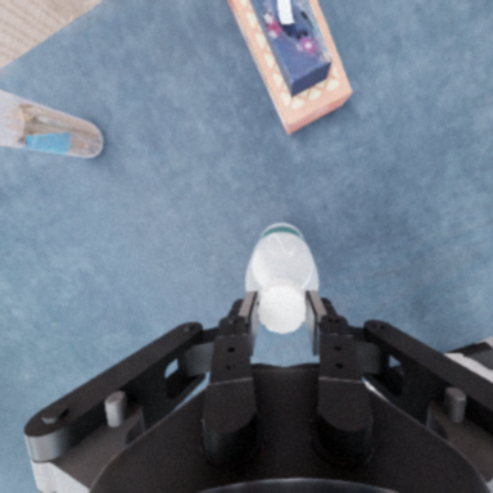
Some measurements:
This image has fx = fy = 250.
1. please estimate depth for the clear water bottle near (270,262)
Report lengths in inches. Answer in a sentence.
It's roughly 6.8 inches from the lens.
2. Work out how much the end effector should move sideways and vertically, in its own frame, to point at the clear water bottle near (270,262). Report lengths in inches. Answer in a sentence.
You'd move 0.3 inches to the left and 0.9 inches up.
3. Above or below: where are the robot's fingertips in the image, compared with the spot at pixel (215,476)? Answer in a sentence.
The robot's fingertips appear above the spot at pixel (215,476) in the image.
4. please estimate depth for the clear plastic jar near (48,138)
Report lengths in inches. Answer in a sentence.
It's roughly 11.6 inches from the lens.
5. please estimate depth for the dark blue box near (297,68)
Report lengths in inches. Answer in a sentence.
It's roughly 10.5 inches from the lens.
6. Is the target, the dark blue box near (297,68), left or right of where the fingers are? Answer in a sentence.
I'd say right.
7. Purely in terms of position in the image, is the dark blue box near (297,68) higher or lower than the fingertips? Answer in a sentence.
In the image, the dark blue box near (297,68) appears higher than the fingertips.
